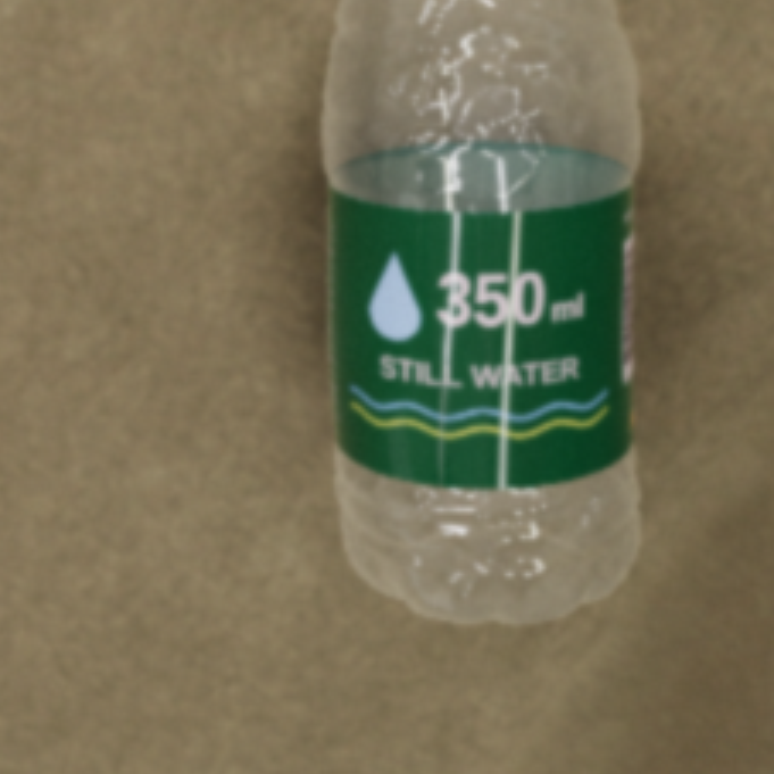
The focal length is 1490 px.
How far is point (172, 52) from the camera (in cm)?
30.2
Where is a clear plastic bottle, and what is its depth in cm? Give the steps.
Location: (448, 213)
Edges: (328, 189), (634, 189)
Span in pixels = 634 − 328 = 306 px
True span ≈ 5.6 cm
Depth = focal length × true span / span in pixels = 1490 × 5.6 / 306 = 27.3 cm
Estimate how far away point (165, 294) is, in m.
0.315
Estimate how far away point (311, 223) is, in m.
0.315
